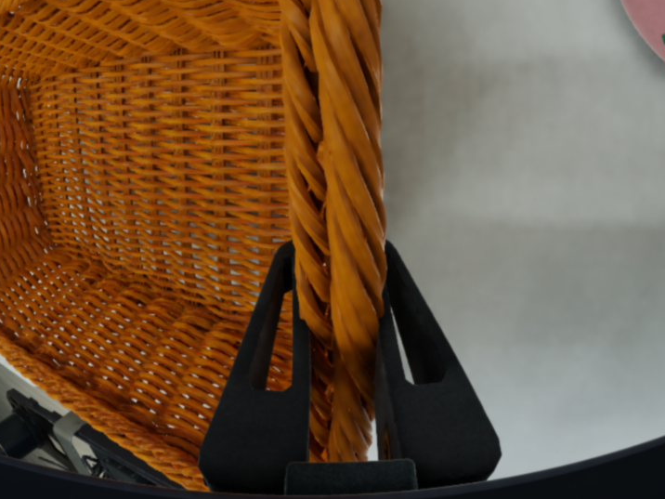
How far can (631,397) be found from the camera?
0.572 feet

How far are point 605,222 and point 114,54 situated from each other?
22.7cm

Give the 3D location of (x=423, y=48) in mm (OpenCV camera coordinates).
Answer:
(37, -78, 161)

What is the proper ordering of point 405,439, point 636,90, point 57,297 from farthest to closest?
point 57,297
point 636,90
point 405,439

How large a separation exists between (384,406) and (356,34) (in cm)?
6.5

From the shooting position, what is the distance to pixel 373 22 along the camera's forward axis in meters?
0.07

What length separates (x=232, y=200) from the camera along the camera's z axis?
0.18 meters

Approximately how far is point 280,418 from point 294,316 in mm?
27

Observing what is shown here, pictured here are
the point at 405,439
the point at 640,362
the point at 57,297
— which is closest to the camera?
the point at 405,439

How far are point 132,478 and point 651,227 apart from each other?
57.6 centimetres

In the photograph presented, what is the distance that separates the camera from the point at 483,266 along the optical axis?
186 millimetres

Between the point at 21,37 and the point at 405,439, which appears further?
the point at 21,37

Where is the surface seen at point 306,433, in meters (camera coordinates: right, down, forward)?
(-0.004, 0.030, 0.068)

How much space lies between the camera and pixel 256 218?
17.5 centimetres

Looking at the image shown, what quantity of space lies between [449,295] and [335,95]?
5.85 inches

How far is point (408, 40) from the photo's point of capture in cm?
16.2

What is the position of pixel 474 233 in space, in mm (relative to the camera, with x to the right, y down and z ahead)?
(60, -6, 182)

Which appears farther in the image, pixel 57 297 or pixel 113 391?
pixel 57 297

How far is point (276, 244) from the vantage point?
0.581 feet

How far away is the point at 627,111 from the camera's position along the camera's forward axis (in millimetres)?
136

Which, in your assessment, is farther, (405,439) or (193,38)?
(193,38)

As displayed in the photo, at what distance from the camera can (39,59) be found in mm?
180

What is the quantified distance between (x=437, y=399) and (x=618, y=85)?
0.14 meters
